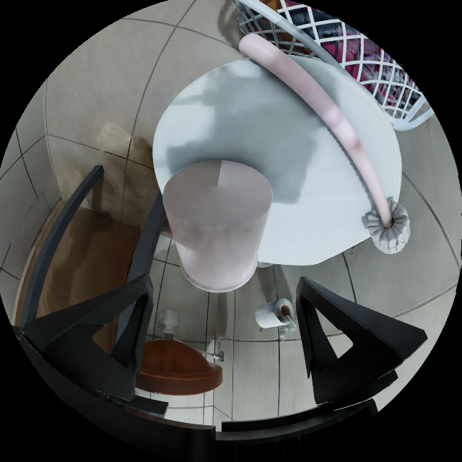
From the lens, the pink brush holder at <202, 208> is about 0.113 m away.
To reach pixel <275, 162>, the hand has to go right.
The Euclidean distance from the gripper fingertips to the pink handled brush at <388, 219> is 0.242 m.
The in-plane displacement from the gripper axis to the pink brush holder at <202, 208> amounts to 0.015 m left and 0.036 m up.
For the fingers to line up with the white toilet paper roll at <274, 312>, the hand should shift 0.144 m right.
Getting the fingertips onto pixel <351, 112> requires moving 0.122 m right, 0.132 m up and 0.068 m forward.
